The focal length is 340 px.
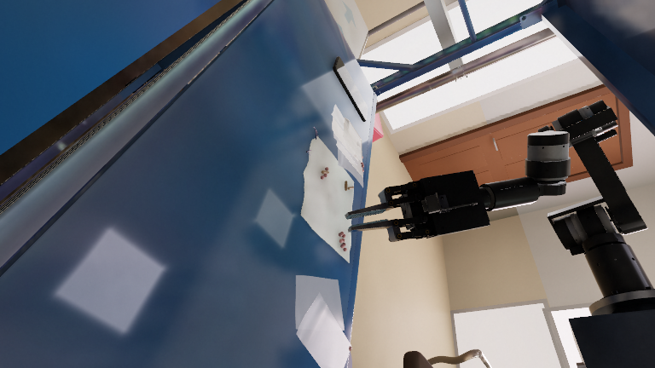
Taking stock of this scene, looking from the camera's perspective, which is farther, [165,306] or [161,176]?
[161,176]

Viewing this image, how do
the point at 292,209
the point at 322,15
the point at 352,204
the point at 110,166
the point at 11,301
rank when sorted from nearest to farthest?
the point at 11,301
the point at 110,166
the point at 292,209
the point at 352,204
the point at 322,15

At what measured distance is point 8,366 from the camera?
183 millimetres

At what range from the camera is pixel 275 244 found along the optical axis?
405 mm

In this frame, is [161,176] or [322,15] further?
[322,15]

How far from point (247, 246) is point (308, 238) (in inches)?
4.76

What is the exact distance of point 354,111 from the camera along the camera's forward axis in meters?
0.803

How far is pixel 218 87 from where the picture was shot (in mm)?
403

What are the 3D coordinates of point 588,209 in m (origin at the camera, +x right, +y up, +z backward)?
(0.660, -0.066, -0.863)

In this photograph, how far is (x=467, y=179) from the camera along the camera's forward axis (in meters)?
0.554

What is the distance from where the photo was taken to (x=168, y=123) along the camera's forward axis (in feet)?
1.063

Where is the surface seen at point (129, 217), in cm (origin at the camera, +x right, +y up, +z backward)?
(-15.3, -2.6, -26.4)

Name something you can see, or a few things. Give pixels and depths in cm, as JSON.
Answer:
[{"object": "translucent bag", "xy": [323, 333], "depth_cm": 41.9}, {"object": "black phone", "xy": [344, 81], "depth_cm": 77.7}, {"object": "office chair", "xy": [414, 357], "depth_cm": 145.2}, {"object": "white cloth", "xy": [321, 212], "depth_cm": 51.9}]

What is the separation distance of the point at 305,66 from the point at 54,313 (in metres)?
0.539

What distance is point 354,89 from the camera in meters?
0.825

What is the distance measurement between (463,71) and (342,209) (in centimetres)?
68.8

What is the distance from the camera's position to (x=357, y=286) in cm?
214.6

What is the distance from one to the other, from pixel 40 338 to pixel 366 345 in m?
2.053
